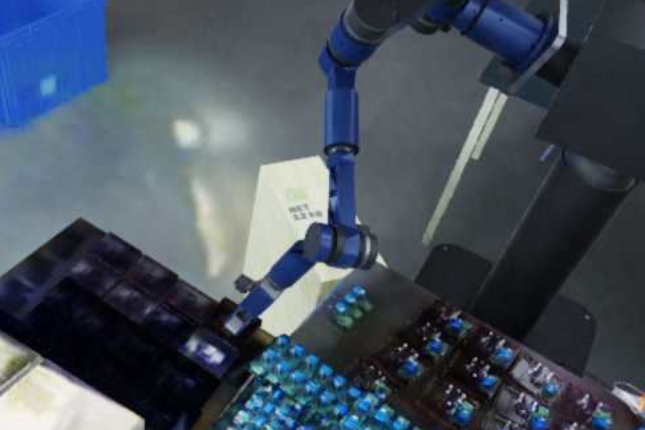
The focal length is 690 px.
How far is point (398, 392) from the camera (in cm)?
126.8
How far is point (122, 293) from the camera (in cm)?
136.7
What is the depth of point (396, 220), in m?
2.641
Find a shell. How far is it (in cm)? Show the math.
Pixel: (171, 325)
Opposite edges: (151, 311), (189, 336)
Size in the image = √((189 - 151)² + (336 - 311)²) = 45 px
True size ≈ 9.1 cm
Distance = focal length × true size / size in the image = 690 × 9.1 / 45 = 139.5 cm
